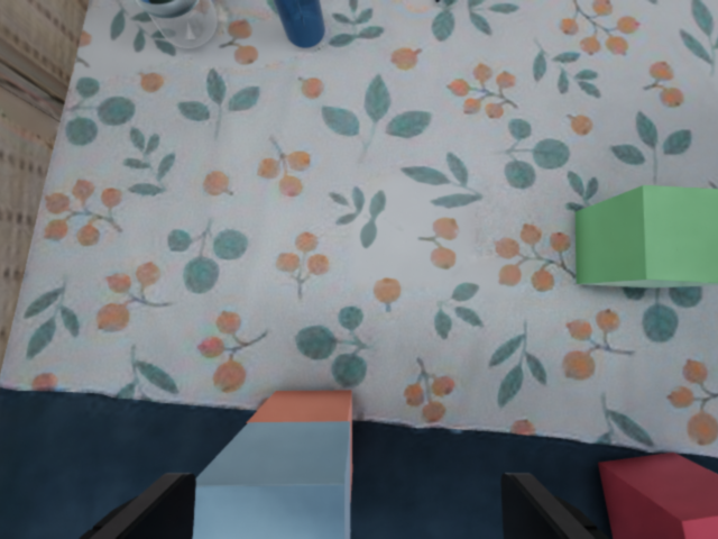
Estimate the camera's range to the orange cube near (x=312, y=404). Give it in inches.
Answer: 9.2 inches
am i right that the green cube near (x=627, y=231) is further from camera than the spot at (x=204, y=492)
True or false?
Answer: true
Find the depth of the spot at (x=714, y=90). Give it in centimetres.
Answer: 29.7 centimetres
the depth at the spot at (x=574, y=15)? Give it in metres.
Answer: 0.306 metres
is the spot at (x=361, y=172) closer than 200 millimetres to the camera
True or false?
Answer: false
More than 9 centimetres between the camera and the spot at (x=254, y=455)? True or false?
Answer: true
